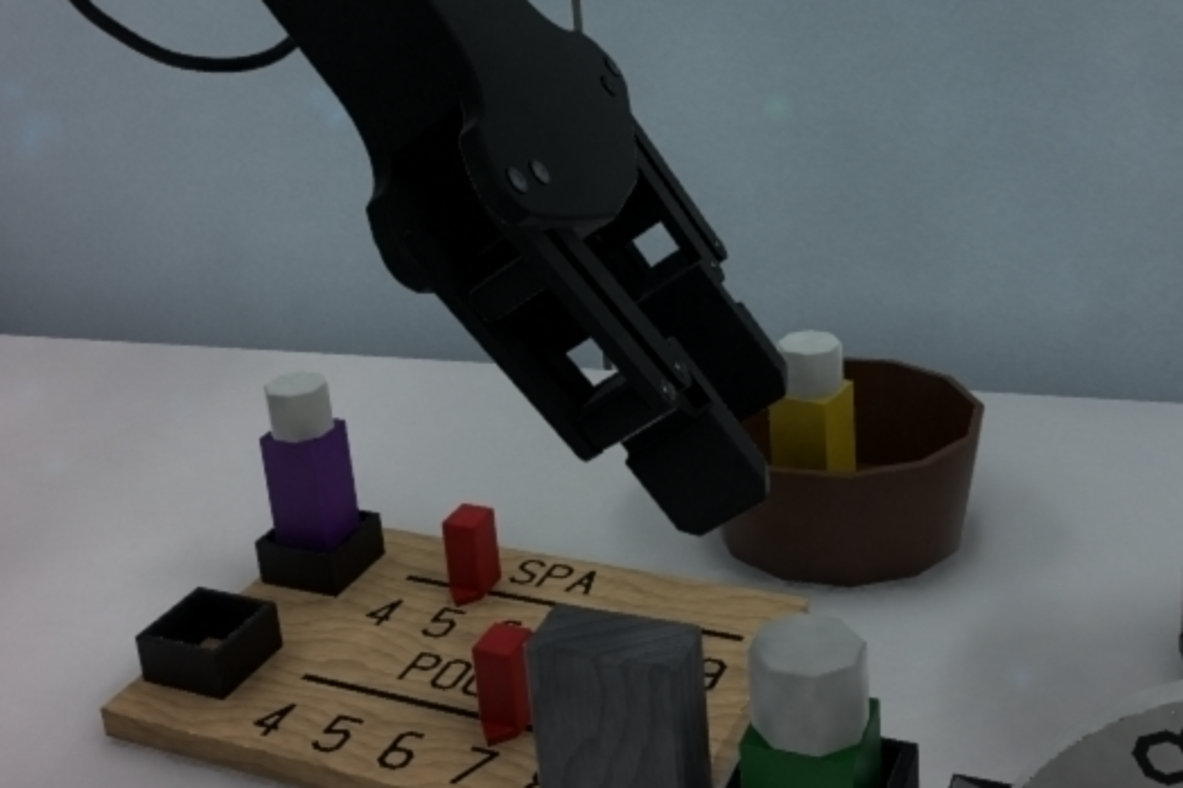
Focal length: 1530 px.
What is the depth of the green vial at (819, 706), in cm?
28.2
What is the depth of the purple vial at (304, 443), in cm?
48.5
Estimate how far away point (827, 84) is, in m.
0.592
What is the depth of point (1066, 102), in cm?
56.1
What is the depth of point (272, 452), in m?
0.481
